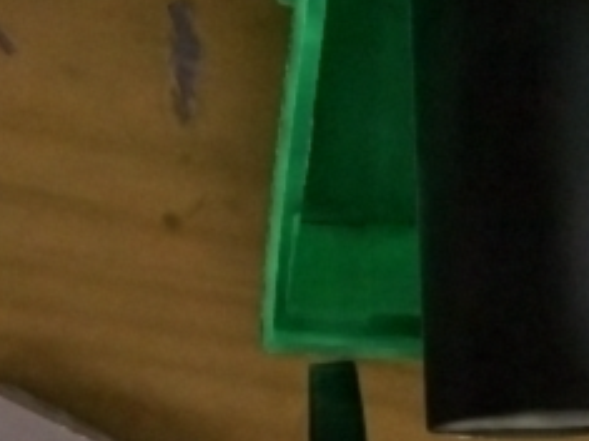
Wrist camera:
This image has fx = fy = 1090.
What is the distance between the camera and the black remote @ (555, 86) in inches?
Answer: 6.8 inches or so.
what is distance of the point at (489, 194) to the camera
[inches]
Answer: Estimated at 6.8 inches.
Quick sanity check: the point at (495, 337) more than 8.4 inches out from the camera? True or false?
Answer: false
I need the actual distance from the point at (489, 194) to the black remote @ (555, 86), not the on-screen one. [inches]
Answer: approx 0.8 inches
